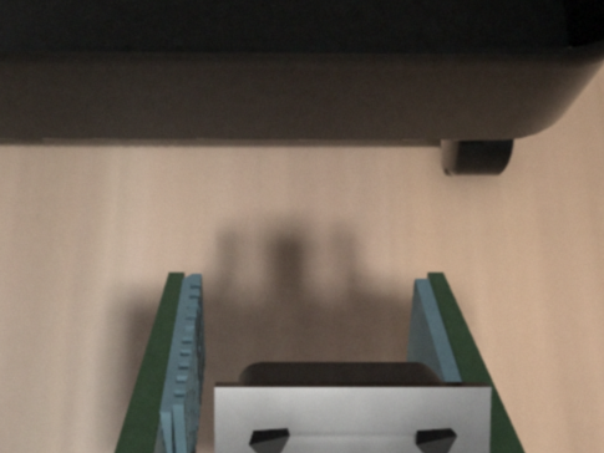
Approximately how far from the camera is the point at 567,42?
386 millimetres

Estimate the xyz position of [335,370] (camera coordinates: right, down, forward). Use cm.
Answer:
(0.4, 1.6, 9.3)

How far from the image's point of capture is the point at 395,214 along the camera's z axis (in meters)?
0.44

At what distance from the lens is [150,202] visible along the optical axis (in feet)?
1.41

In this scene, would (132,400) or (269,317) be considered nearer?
(132,400)

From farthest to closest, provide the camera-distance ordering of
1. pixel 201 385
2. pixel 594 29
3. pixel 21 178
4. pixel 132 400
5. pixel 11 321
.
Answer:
pixel 21 178, pixel 11 321, pixel 594 29, pixel 201 385, pixel 132 400

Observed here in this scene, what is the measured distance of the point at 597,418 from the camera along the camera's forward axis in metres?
0.40

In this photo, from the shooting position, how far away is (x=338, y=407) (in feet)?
0.26

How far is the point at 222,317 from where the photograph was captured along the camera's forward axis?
0.41 metres

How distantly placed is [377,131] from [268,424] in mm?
283

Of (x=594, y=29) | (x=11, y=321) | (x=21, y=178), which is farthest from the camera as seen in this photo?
(x=21, y=178)

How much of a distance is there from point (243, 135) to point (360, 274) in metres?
0.11

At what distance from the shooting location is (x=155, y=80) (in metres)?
0.31

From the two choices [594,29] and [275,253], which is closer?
[594,29]

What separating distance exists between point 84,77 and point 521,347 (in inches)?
9.75

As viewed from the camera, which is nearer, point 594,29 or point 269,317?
point 594,29

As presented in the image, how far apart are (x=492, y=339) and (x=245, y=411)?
1.154ft

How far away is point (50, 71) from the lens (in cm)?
30.2

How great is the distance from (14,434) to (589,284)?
0.29m

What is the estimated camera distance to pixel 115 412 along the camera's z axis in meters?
0.39

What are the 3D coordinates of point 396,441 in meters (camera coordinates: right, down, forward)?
(0.009, 0.021, 0.081)

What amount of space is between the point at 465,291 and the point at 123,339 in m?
0.17

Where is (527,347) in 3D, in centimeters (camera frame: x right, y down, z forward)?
(11.2, 6.1, 41.4)
